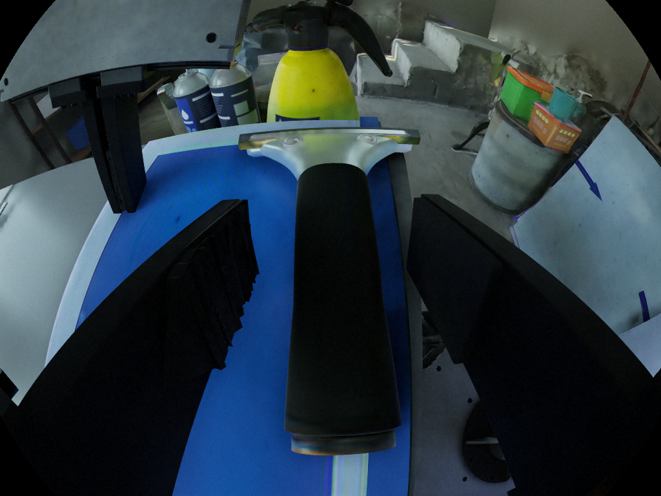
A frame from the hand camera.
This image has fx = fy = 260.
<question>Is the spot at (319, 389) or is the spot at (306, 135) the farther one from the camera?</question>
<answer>spot at (306, 135)</answer>
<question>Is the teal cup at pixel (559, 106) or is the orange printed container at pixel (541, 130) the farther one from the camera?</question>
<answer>orange printed container</answer>
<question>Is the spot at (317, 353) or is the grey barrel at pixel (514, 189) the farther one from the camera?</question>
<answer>grey barrel at pixel (514, 189)</answer>
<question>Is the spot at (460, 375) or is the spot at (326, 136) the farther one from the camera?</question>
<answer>spot at (460, 375)</answer>
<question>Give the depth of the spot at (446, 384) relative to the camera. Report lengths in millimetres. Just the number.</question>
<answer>451</answer>
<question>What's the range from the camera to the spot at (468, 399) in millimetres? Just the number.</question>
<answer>427</answer>
